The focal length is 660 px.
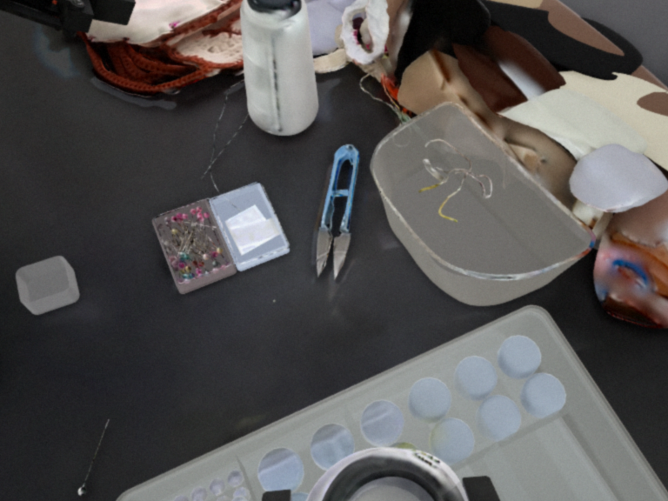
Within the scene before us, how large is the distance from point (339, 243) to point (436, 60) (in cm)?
14.4

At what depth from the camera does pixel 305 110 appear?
1.513 ft

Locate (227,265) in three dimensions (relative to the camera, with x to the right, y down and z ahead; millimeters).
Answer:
(-67, 9, 420)

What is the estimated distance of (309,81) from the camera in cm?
44.6

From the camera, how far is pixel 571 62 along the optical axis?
1.480 ft

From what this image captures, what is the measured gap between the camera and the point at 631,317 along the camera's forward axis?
40.7cm

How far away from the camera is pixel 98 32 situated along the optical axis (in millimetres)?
508

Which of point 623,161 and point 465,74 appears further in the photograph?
point 465,74

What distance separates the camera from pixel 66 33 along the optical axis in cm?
32.5

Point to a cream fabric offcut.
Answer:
(572,108)

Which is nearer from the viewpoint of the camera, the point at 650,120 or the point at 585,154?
the point at 585,154

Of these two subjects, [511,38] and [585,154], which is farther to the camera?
[511,38]

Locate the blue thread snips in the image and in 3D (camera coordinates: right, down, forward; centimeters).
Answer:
(344, 240), at (0.7, -0.7, 43.6)

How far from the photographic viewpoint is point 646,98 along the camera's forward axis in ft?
1.507

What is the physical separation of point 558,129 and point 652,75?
0.160m

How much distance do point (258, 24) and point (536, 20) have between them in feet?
0.700

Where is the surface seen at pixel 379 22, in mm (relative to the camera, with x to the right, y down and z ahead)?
(31, -156, 445)

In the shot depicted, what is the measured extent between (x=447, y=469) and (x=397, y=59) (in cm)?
36.3

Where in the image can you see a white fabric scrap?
[377, 34]

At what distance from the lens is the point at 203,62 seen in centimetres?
49.8
